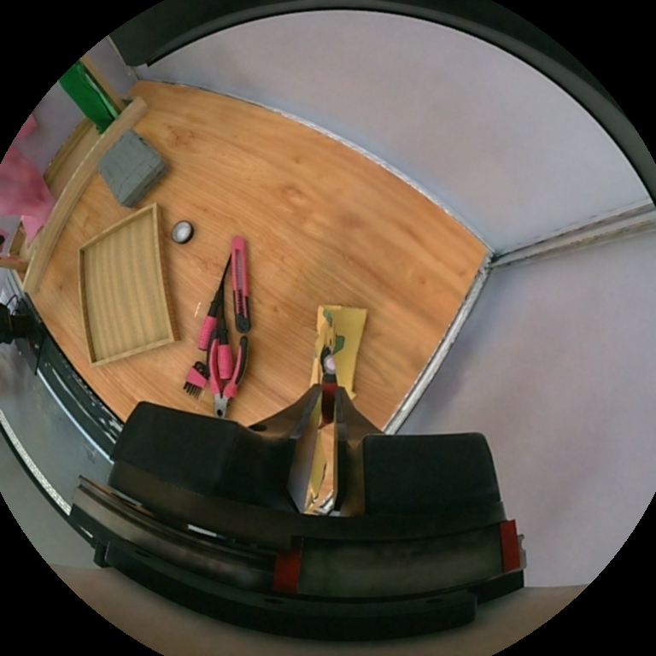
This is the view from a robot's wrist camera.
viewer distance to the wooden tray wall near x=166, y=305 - 35 cm
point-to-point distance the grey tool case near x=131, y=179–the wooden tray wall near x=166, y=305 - 27 cm
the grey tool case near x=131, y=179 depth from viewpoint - 32 cm
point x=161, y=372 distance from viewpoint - 38 cm
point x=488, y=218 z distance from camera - 39 cm
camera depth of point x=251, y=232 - 39 cm
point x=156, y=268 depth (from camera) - 37 cm
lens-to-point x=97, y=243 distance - 35 cm
